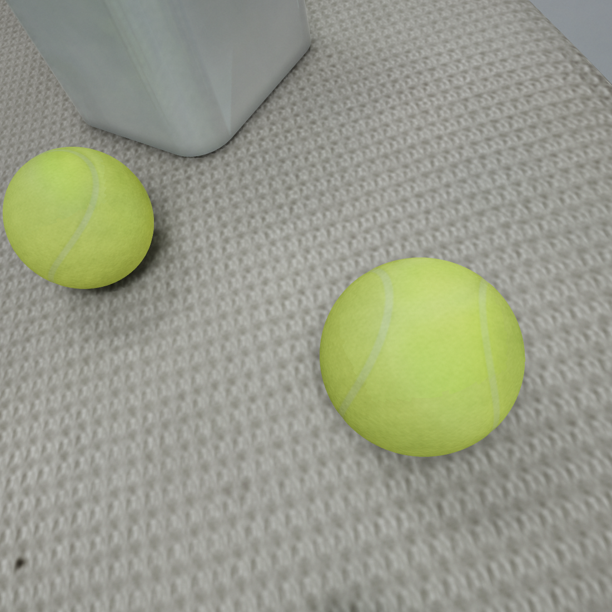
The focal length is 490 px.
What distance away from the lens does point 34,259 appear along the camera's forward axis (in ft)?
0.705

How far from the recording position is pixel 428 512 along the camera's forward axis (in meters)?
0.176

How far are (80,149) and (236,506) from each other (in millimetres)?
170

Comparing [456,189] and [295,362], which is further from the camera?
[456,189]

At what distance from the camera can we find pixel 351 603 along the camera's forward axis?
0.165 m

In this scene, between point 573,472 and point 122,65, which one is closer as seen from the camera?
point 573,472

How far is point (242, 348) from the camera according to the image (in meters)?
0.224

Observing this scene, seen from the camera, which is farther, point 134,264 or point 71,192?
point 134,264

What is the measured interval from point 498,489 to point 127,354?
17.0 cm

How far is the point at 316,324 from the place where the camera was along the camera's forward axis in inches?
8.84

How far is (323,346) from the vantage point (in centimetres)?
16.4

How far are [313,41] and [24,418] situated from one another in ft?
0.959

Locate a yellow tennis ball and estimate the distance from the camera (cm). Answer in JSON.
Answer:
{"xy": [94, 221], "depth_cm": 21.0}

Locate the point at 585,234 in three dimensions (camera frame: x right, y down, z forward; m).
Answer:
(0.124, -0.032, 0.225)

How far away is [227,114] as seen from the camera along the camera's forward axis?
0.289 m

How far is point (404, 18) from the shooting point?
33.5cm

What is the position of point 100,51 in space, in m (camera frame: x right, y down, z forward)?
(-0.107, -0.132, 0.257)

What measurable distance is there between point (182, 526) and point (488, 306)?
0.454 feet
